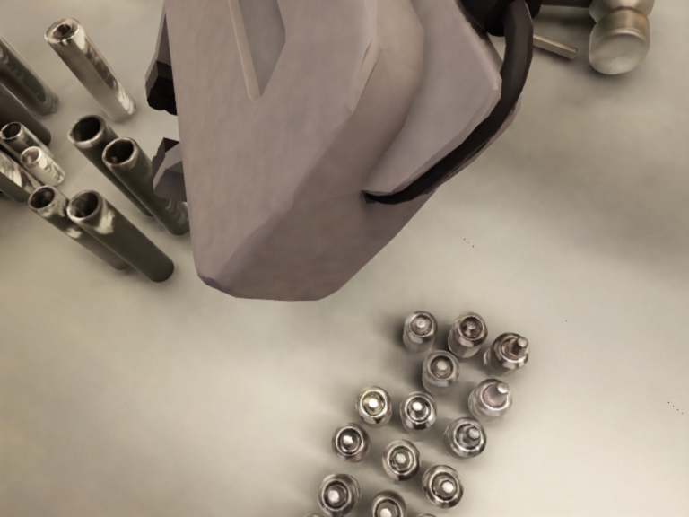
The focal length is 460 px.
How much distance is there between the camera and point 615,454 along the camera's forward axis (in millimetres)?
178

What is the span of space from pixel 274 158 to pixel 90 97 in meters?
0.272

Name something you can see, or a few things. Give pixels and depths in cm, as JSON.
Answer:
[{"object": "bit socket", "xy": [496, 398], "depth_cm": 16.1}, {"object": "metal socket", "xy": [34, 100], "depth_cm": 28.0}]

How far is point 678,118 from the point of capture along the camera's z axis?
241 millimetres

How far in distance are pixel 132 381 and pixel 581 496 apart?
19.5 centimetres

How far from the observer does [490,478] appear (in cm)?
17.9

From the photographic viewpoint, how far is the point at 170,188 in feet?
0.567

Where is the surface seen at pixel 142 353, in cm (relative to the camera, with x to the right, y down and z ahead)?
(-9.6, 4.5, 21.7)

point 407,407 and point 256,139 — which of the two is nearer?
point 256,139

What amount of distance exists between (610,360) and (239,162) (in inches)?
6.98

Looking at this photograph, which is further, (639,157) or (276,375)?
(639,157)

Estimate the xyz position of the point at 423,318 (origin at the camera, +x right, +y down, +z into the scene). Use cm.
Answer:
(3.3, 2.5, 19.1)

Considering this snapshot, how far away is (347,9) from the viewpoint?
0.074 meters

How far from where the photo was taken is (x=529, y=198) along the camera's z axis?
0.754ft

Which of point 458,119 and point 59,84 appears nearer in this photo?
point 458,119

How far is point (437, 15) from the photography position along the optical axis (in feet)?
0.252

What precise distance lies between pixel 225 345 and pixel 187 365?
19 mm

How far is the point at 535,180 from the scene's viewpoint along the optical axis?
23.4 cm
